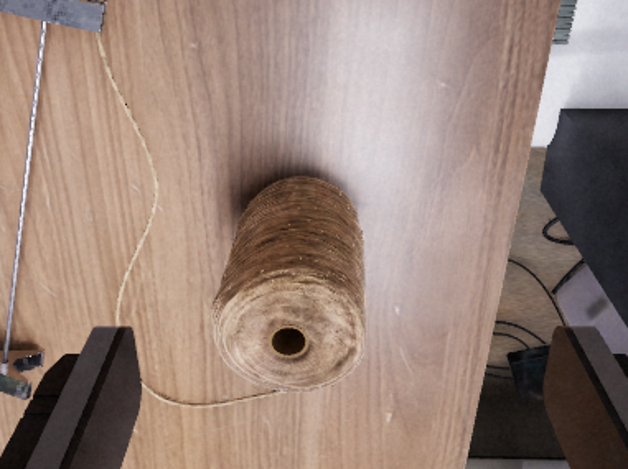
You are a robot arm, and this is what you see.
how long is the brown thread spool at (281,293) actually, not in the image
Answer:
I'd guess 109 mm.
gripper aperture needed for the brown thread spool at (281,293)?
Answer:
67 mm, roughly.
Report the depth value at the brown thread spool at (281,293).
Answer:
Approximately 267 mm.
